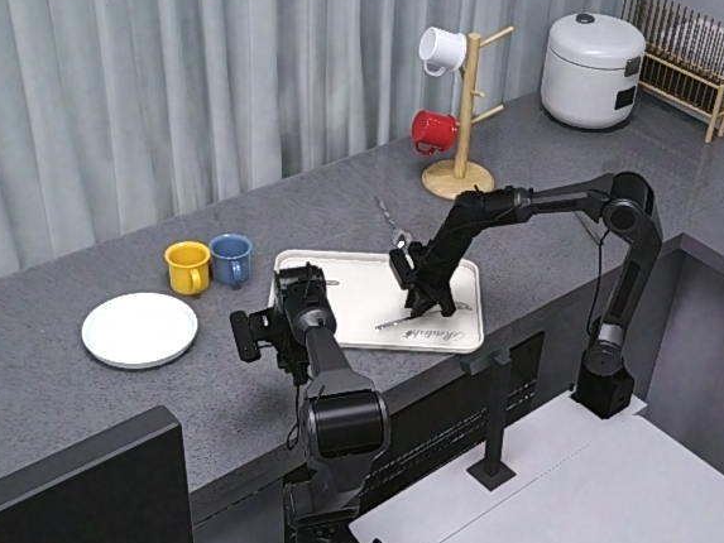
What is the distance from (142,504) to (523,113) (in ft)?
5.638

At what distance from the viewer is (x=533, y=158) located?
90.70 inches

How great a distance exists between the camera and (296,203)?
2.116 m

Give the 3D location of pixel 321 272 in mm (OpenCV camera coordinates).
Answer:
(-53, 1, 1407)

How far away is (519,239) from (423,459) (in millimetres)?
476

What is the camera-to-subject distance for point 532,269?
1966mm

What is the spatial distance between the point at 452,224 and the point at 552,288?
352 mm

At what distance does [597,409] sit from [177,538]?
95.5cm

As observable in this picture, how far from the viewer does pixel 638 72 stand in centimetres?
235.1

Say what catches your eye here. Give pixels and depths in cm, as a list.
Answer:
- white plate [139,336]: 176.9 cm
- white mug [444,51]: 199.6 cm
- wooden mug tree [446,176]: 220.4 cm
- rice cooker [586,86]: 232.0 cm
- yellow mug [182,263]: 190.0 cm
- blue mug [228,267]: 186.7 cm

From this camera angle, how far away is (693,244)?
6.831 ft

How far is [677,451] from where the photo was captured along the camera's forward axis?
67.15 inches

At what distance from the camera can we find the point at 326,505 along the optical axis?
1333mm

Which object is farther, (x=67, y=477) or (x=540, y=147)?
(x=540, y=147)

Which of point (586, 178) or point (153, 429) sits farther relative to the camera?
point (586, 178)

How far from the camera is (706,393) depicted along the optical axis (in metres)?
2.363

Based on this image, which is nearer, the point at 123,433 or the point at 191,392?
the point at 123,433

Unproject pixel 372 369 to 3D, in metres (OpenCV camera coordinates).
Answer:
(0.017, 0.161, 1.724)
